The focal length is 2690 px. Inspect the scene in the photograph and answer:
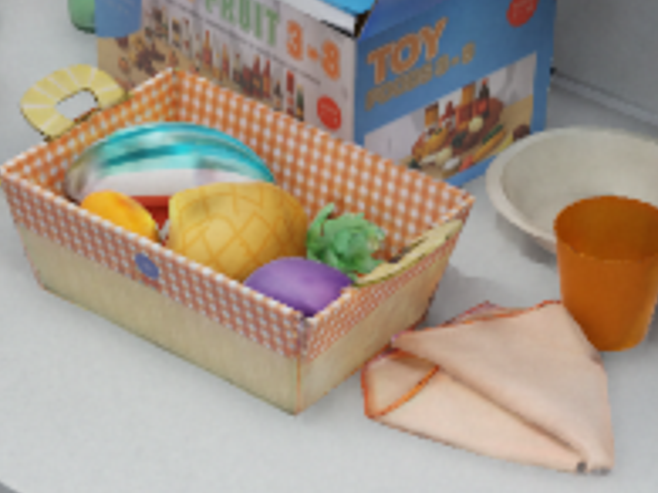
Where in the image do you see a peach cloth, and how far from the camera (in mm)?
(514, 390), 1718 mm

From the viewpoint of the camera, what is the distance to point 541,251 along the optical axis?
1887 millimetres

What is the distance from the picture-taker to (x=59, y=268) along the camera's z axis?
1801 mm

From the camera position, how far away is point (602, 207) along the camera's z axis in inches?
70.88

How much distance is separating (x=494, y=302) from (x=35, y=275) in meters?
0.31

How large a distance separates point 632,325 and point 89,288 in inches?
14.10

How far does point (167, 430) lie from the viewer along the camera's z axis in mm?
1711

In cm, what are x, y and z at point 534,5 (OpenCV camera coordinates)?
(14.5, -17.0, 192.1)

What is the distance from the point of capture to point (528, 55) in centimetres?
194.1

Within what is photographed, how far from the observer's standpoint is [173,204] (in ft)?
5.83

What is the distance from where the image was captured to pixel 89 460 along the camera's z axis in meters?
1.68

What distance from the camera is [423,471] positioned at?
5.519 feet

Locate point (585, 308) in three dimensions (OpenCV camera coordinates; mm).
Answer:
(166, 41, 1768)

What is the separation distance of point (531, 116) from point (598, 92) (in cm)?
10.5

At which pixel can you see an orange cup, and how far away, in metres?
(615, 288), 1.748 metres

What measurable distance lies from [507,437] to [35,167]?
370 mm
